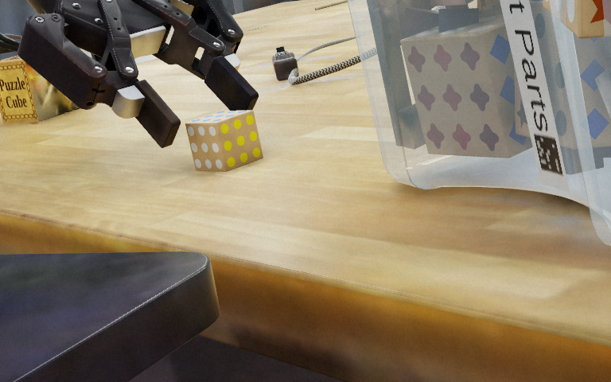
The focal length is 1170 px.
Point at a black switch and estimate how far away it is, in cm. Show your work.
Pixel: (279, 61)
Endpoints: (273, 68), (297, 62)
Size in pixels = sqrt((297 - 273)^2 + (68 - 62)^2) = 25 px
True size: about 2.1 cm
Distance = focal length * true size / size in pixels = 1170 * 2.1 / 25 = 98.3 cm
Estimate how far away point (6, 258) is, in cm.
44.0
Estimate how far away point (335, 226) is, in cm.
52.1
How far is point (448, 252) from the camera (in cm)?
45.2
